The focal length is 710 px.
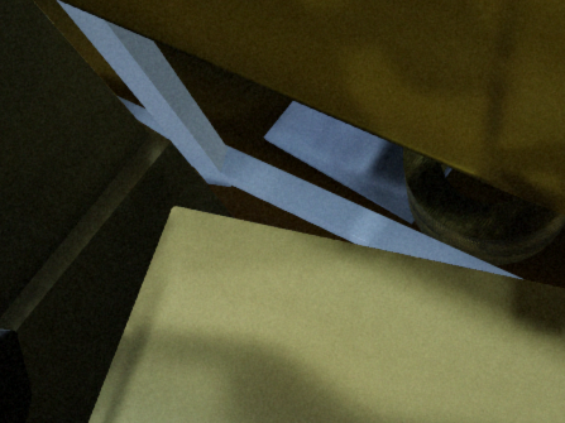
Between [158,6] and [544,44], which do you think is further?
[158,6]

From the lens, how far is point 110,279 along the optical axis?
33.5 centimetres

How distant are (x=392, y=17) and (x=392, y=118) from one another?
6.9 cm

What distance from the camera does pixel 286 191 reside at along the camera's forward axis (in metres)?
0.552

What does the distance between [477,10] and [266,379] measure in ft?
0.497

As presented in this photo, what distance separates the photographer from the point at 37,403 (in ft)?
1.113

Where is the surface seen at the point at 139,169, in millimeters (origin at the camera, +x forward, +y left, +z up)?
(317, 63, 18)

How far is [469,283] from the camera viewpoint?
10.24 inches

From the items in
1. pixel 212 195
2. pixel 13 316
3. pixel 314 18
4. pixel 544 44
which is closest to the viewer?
pixel 544 44

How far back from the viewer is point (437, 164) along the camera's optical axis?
19.30 inches

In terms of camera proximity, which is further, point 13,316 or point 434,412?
point 13,316

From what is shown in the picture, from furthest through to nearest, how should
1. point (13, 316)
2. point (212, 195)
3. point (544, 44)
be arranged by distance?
point (212, 195)
point (13, 316)
point (544, 44)

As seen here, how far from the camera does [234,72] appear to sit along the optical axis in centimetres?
32.9

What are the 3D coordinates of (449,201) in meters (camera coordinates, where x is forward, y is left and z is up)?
(0.479, -0.114, 0.007)

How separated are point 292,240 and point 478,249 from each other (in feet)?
0.792

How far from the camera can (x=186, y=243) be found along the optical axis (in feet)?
0.973

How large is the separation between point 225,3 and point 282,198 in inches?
11.41

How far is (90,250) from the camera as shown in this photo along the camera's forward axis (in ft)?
1.025

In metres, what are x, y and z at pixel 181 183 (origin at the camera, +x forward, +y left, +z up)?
(0.341, 0.048, 0.013)

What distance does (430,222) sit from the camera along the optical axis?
492 mm

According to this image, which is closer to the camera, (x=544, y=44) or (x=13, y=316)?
(x=544, y=44)

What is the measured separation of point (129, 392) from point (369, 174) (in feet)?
1.087
